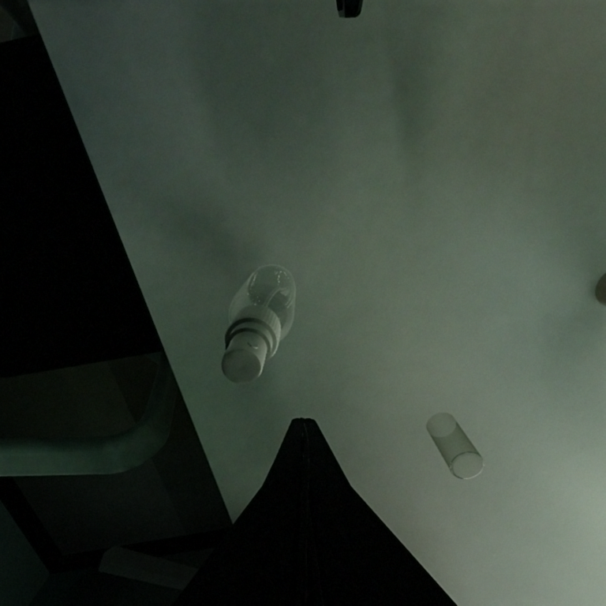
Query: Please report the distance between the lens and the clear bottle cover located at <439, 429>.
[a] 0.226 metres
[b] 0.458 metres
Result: [a] 0.226 metres
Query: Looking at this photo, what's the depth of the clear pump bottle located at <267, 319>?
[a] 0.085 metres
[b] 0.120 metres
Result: [b] 0.120 metres
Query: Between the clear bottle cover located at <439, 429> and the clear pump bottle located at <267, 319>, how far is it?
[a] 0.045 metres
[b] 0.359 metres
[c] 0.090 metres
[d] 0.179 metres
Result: [d] 0.179 metres
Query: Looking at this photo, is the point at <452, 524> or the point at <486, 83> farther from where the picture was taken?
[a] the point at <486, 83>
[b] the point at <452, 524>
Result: [b] the point at <452, 524>
